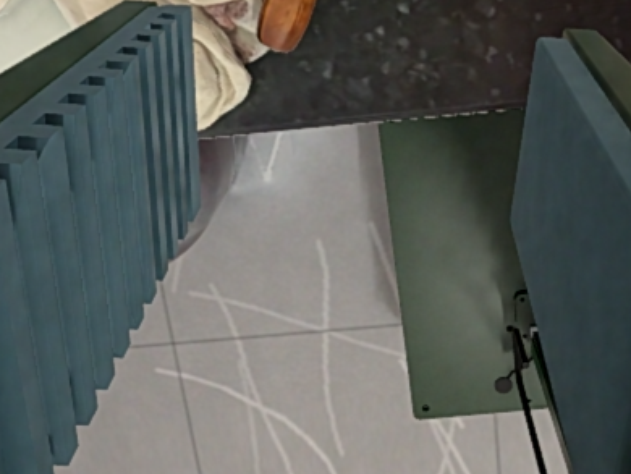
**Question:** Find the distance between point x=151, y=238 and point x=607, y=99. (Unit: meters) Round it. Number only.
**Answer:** 0.04

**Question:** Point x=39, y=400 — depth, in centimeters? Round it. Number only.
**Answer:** 5

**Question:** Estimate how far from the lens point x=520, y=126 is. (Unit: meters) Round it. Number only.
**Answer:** 1.05

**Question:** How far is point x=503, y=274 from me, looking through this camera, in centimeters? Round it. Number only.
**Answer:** 113

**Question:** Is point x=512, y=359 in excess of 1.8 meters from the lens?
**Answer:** No.

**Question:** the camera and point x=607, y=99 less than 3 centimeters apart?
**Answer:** No.

